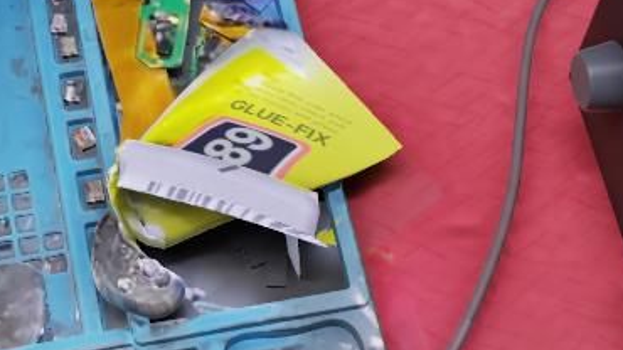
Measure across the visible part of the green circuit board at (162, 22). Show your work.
Physical size ~ 1.7 cm
Edge pixels: (138, 22), (188, 24)
Size in the image = sqrt((188 - 138)**2 + (24 - 22)**2) = 50 px
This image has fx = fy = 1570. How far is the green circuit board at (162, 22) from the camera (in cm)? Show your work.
Depth = focal length * physical size / size in the image = 1570 * 1.7 / 50 = 53.4 cm
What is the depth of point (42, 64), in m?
0.525
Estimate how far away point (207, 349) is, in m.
0.478
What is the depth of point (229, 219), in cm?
48.4
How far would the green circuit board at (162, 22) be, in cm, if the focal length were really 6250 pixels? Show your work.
Depth = focal length * physical size / size in the image = 6250 * 1.7 / 50 = 212.5 cm
